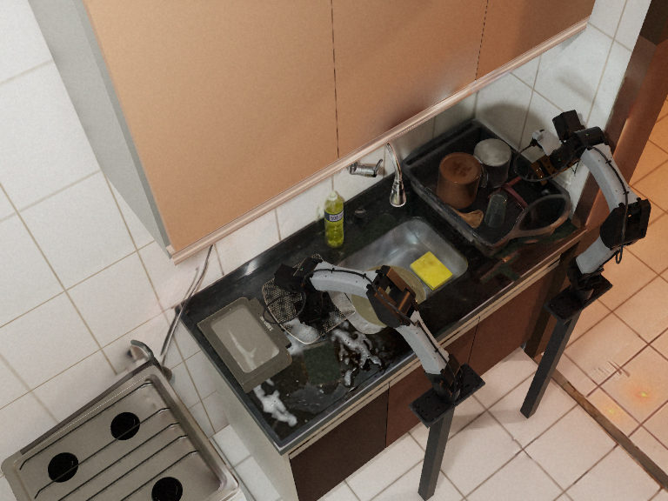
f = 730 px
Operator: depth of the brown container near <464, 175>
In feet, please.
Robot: 7.4 feet
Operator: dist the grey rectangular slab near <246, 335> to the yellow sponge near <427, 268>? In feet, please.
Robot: 2.1 feet
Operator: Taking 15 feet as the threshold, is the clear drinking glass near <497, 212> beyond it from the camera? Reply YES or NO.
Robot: NO
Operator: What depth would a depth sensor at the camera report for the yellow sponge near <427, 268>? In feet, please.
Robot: 7.7 feet
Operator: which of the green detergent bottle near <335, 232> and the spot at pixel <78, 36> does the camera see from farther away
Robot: the green detergent bottle near <335, 232>
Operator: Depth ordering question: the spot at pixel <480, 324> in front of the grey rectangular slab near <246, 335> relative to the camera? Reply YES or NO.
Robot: NO
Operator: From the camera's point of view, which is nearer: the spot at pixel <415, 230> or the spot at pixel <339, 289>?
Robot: the spot at pixel <339, 289>
